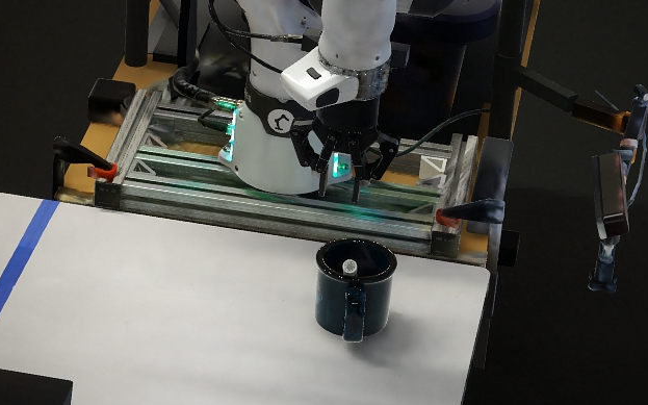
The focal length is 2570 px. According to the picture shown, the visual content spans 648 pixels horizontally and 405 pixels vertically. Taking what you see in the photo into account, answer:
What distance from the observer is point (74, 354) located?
3.248m

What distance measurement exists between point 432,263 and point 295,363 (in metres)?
0.315

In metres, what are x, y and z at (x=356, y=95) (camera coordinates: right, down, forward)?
(0.039, -0.128, 3.077)

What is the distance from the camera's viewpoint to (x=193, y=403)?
10.425 ft

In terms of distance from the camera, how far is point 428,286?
11.295 feet

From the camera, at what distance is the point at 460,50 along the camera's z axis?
3.723m

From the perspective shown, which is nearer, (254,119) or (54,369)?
(54,369)

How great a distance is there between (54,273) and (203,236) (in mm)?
224

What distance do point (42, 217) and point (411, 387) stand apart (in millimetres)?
609

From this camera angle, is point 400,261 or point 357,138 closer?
point 357,138

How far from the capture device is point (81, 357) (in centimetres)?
324.4

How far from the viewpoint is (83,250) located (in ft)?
11.343

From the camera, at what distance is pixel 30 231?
11.441ft

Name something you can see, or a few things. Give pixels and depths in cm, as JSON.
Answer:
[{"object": "dark blue mug", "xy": [350, 303], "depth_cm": 326.1}]

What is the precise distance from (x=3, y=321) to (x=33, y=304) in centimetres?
5.5

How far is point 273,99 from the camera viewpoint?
136.04 inches

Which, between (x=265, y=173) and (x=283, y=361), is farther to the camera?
(x=265, y=173)

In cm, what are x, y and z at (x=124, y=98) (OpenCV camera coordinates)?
(-29.0, -15.1, 372.9)
